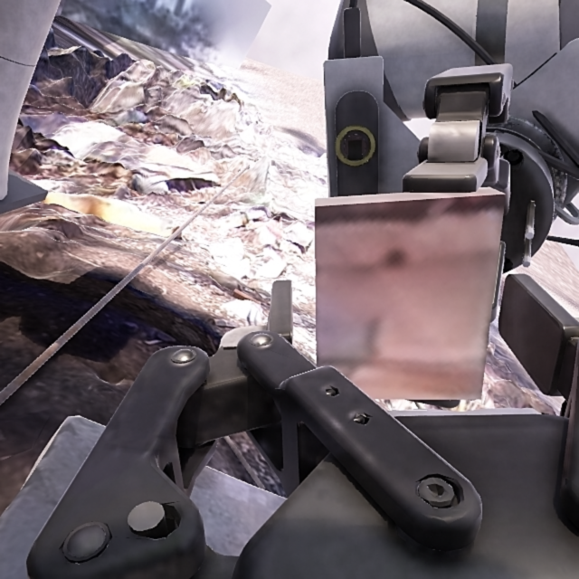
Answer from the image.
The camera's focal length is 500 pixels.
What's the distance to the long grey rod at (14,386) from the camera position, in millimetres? 448 millimetres
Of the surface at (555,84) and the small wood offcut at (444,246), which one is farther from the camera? the surface at (555,84)
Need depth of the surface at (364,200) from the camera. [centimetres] 14.2 centimetres
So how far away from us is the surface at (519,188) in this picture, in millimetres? 245 millimetres
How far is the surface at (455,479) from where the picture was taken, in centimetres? 7.2 centimetres
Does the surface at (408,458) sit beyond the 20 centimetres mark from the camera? no
